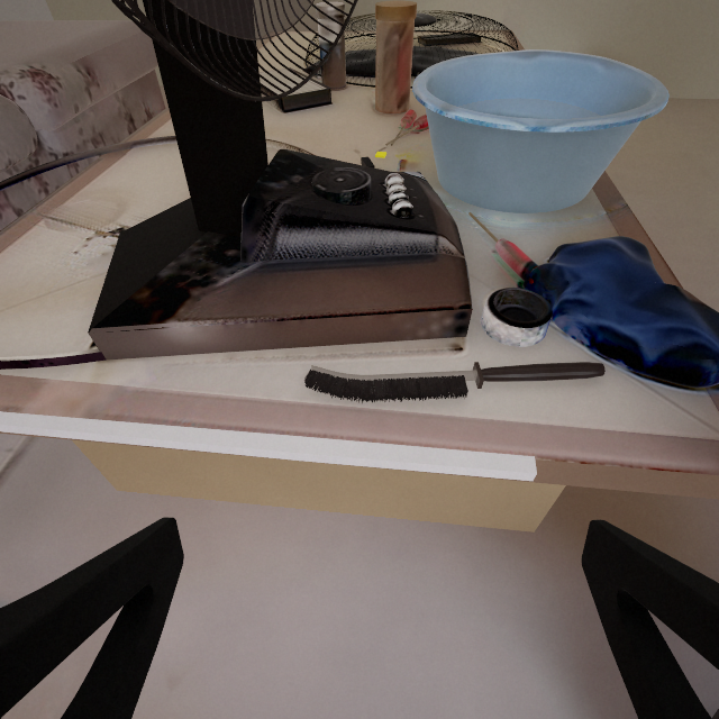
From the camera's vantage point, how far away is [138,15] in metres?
0.17

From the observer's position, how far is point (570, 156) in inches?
17.44

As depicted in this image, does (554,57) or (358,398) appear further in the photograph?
(554,57)

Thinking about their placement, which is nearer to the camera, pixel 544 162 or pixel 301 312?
pixel 301 312

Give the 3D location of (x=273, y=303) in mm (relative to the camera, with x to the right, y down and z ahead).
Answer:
(-69, -45, 344)

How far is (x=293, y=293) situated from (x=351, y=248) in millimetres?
69

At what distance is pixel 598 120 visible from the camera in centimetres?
40.4

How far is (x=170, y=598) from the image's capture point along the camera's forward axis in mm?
101

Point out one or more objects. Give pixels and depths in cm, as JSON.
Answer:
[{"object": "dark blue cloth", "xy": [602, 300], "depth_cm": 34.6}, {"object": "red screwdriver", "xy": [512, 257], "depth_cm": 42.0}, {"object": "short hollow cylinder", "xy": [530, 324], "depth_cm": 34.2}, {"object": "jar", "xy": [389, 101], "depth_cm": 75.4}, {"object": "thin dark curved strip", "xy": [130, 144], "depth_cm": 66.8}, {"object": "long handled cleaning brush", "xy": [434, 381], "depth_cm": 31.8}]

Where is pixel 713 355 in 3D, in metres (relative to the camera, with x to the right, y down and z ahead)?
(0.257, -0.003, 0.312)

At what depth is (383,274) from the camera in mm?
365

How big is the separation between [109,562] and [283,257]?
32.6cm

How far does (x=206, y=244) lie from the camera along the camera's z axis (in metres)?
0.41

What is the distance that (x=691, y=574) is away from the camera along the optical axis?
2.95 inches

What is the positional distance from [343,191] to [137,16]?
216mm

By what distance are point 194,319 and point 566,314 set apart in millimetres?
303

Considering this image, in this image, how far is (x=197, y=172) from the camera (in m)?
0.38

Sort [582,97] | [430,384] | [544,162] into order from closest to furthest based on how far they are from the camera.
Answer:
[430,384]
[544,162]
[582,97]
